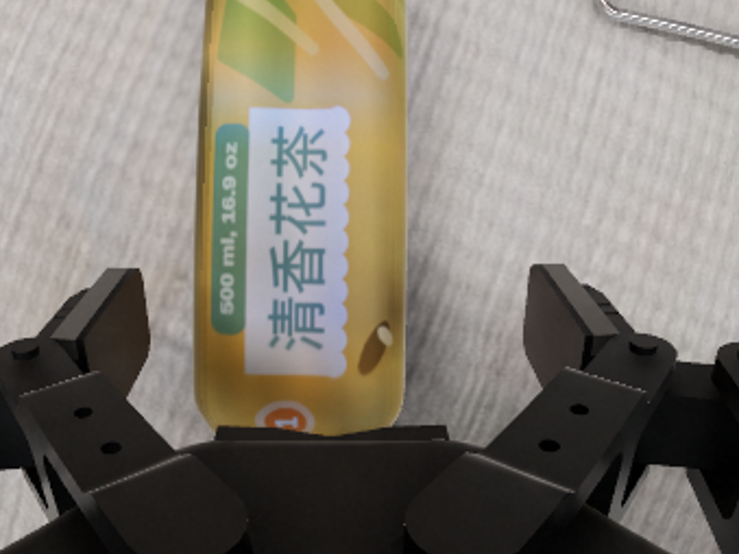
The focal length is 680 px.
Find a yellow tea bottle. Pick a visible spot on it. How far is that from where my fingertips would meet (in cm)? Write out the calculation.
Where the fingertips would meet: at (335, 296), depth ≈ 15.3 cm
Yellow tea bottle: at (271, 203), depth ≈ 17.2 cm
Forward = object depth - fingertip depth = 17.2 - 15.3 = 1.9 cm
Right of the fingertips ≈ -1.6 cm
Down from the fingertips ≈ -2.1 cm
Distance = √(forward² + right² + down²) = √(1.9² + (-1.6)² + (-2.1)²) = 3.3 cm
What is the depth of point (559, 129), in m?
0.233
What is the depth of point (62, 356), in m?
0.101
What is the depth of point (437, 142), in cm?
23.2
